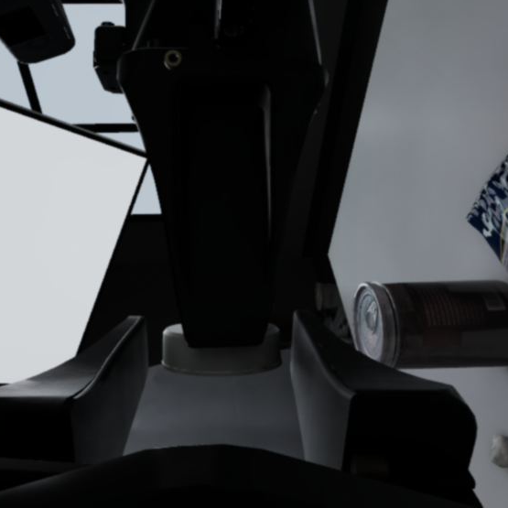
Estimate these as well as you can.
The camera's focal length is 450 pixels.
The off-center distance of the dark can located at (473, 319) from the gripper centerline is nineteen centimetres to the right.
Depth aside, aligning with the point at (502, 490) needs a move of twenty-four centimetres to the right and twenty-five centimetres down.
